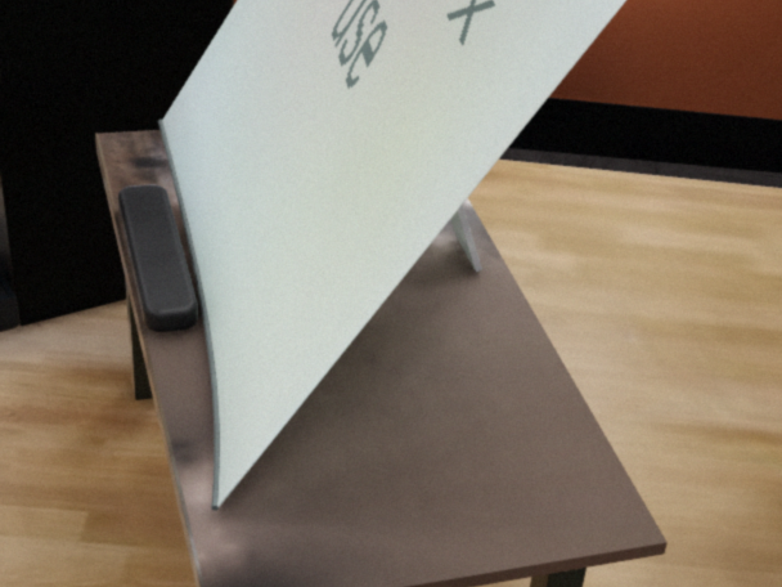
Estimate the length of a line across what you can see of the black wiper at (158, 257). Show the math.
Real size ~ 2.9 cm
Endpoints: (131, 263), (183, 252)
Size in the image = sqrt((183 - 131)**2 + (263 - 252)**2) = 53 px
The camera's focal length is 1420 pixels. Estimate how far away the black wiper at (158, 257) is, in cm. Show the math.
Distance = focal length * real size / size in the image = 1420 * 2.9 / 53 = 77.7 cm
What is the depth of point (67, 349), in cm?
104.1
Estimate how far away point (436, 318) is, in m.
0.79
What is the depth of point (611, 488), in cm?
69.2
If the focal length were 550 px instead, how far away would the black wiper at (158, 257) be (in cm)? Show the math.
Distance = focal length * real size / size in the image = 550 * 2.9 / 53 = 30.1 cm
